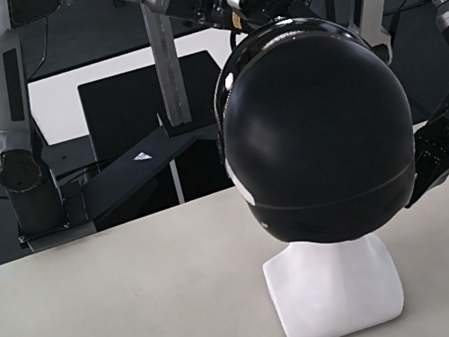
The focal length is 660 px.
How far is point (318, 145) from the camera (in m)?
0.634
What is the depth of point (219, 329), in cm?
87.1
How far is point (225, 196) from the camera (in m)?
1.114
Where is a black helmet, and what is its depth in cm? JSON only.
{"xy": [277, 107], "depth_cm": 65.3}
